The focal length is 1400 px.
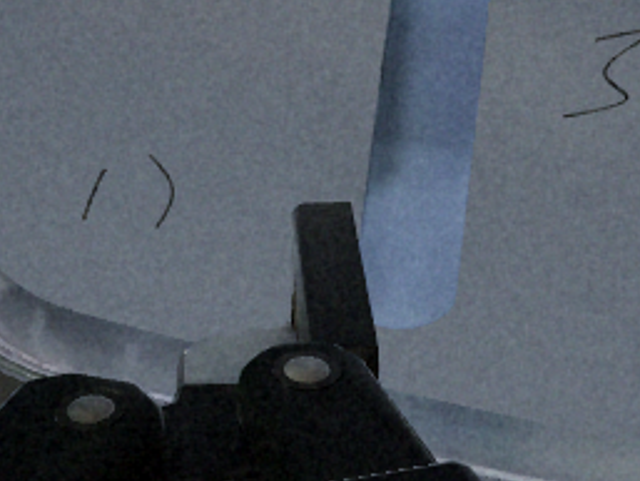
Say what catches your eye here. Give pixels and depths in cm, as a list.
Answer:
- blue fork (422, 11): 19.4 cm

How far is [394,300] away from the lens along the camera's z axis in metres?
0.238

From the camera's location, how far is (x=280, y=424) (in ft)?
0.367

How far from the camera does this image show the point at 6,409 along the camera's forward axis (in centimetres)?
11.3

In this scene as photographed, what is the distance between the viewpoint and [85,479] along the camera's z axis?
0.106m

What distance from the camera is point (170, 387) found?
0.237 m

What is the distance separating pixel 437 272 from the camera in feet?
0.764
